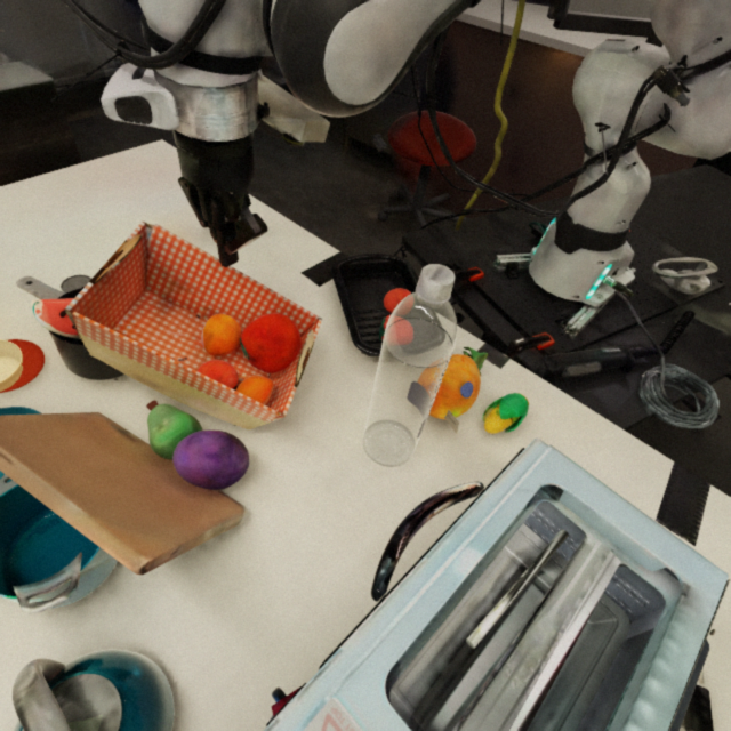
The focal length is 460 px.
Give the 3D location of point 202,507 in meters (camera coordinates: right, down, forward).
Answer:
(-0.177, 0.154, 0.501)

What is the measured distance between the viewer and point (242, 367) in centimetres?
66.0

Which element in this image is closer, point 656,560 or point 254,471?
point 656,560

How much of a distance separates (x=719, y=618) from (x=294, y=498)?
0.511 metres

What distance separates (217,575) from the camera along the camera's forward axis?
503mm

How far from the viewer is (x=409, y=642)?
300 mm

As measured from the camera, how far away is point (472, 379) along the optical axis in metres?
0.629

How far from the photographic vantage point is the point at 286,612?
0.486 m

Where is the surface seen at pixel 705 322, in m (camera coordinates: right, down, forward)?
(0.705, -0.089, 0.958)

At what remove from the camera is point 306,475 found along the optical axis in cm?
59.1

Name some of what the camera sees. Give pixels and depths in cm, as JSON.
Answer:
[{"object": "red swivel stool", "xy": [408, 143], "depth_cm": 195.7}, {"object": "orange toy fruit", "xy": [216, 330], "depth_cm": 61.0}, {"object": "light blue toaster oven", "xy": [400, 626], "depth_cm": 30.6}, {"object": "brown cardboard box", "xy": [161, 516], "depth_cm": 44.7}, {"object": "clear water bottle", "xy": [415, 366], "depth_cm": 45.2}]

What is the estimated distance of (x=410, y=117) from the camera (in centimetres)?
206.2

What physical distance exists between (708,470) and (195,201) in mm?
1833

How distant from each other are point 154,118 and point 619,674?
0.602m

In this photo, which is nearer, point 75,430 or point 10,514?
point 10,514

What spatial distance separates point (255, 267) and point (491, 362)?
0.457m

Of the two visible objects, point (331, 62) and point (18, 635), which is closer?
point (331, 62)

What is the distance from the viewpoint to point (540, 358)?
0.837 m
